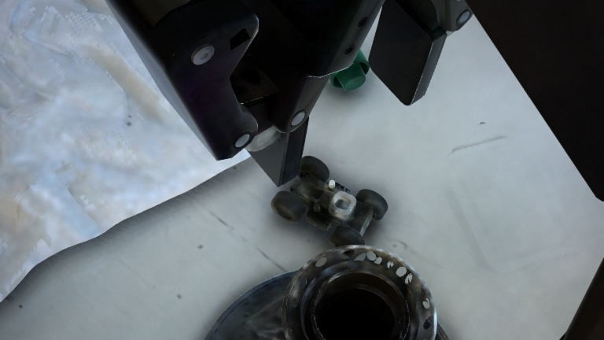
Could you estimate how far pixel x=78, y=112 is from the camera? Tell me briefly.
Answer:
0.354 m.
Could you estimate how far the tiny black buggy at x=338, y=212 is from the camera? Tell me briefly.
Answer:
0.334 m.
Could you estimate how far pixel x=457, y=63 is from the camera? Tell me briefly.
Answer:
0.389 m.
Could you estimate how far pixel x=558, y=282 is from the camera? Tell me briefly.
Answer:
0.344 m.
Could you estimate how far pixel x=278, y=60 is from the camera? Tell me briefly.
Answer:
0.232 m.
